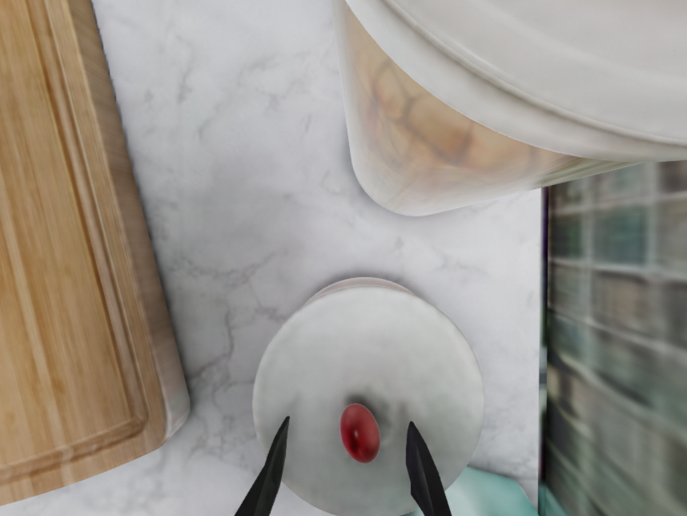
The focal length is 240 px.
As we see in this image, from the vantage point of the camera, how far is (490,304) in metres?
0.174

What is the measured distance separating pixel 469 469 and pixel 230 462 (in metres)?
0.177

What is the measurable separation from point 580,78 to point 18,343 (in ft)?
0.969

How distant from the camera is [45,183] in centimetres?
17.0

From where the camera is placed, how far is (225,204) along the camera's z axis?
182mm

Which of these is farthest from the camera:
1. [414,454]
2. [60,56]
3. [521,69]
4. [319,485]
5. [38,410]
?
[38,410]

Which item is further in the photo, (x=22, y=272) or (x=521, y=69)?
(x=22, y=272)

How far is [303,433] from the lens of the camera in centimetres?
12.7

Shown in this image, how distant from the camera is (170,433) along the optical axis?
18.2cm

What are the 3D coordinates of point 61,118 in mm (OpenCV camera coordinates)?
(-183, -95, 165)

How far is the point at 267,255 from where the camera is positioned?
184mm

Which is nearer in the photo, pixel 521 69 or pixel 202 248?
pixel 521 69

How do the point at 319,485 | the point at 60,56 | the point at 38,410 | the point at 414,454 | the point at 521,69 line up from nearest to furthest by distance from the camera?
1. the point at 521,69
2. the point at 414,454
3. the point at 319,485
4. the point at 60,56
5. the point at 38,410

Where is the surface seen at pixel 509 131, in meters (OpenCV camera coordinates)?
(0.022, -0.017, 0.029)

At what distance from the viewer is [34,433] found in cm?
18.8

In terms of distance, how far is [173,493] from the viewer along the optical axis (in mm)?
208

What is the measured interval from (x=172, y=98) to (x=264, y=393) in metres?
0.209

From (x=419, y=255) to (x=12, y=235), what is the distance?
0.275 m

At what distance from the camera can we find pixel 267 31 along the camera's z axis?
167 mm

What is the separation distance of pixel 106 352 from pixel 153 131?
157 millimetres

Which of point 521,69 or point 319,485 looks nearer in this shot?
point 521,69

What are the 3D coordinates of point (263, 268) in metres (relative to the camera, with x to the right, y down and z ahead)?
(-0.057, 0.005, 0.185)

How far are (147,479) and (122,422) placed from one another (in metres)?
0.063
